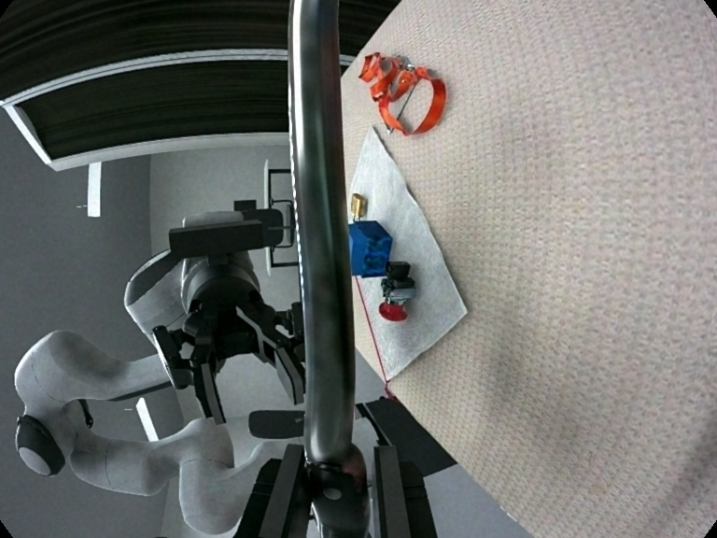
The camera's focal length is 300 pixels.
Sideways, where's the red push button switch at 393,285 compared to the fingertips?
From here, 4.6 cm right.
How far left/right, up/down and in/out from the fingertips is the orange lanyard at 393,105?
Head 5.4 cm right, 23.6 cm up and 34.9 cm forward.
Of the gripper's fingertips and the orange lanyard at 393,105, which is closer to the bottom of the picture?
The gripper's fingertips are nearer the bottom of the picture than the orange lanyard at 393,105.
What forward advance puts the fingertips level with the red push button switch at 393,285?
27.9 cm in the pointing direction.
